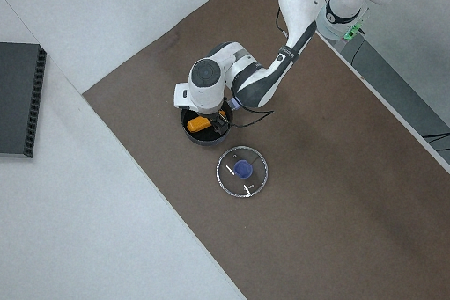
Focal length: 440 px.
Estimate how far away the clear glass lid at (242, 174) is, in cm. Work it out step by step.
Physical span ~ 17.1 cm
Endpoints: (242, 146), (242, 197)
Span in the image = 197 - 146 = 51 px
Distance = focal length * physical span / span in the image = 440 * 17.1 / 51 = 147.5 cm
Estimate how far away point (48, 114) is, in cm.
149.4
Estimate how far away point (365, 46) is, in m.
2.418
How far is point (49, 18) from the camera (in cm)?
157.6
